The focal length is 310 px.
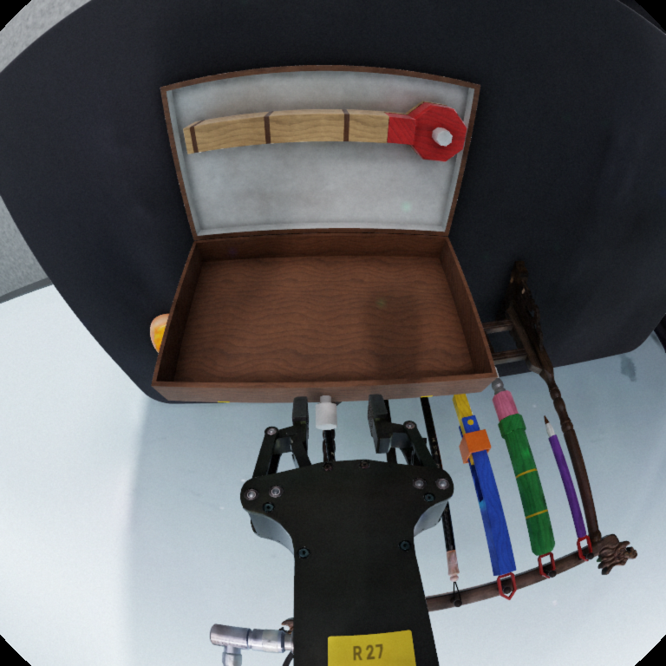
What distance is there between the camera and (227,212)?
277 millimetres

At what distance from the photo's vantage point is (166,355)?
22.2cm

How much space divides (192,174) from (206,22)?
14.5cm

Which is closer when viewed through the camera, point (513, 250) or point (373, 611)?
point (373, 611)

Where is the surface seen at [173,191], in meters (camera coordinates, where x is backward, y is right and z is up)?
(-0.259, -0.159, 0.142)

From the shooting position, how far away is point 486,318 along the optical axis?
42.3 centimetres

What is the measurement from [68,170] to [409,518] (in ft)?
1.36

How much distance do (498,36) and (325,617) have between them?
0.38 m

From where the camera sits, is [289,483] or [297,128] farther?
[297,128]

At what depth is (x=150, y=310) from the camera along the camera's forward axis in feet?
1.24

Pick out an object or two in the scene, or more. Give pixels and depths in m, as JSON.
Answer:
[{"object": "dark wooden brush stand", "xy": [511, 315], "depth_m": 0.351}, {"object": "thin brush", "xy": [578, 527], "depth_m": 0.171}, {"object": "thick green cylinder", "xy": [516, 447], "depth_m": 0.235}, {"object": "black hanging brush", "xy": [446, 514], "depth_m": 0.213}, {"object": "flat wooden toy", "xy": [428, 130], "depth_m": 0.202}, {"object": "case", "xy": [341, 292], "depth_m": 0.286}]

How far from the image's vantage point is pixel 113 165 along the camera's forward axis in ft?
0.74

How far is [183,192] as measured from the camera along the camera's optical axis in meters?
0.24

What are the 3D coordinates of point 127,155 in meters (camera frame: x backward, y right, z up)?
(-0.221, -0.201, 0.173)

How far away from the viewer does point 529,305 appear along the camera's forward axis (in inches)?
12.71

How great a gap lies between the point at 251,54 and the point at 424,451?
0.30 m

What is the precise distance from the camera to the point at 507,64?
6.67 inches

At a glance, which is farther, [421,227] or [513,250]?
[513,250]
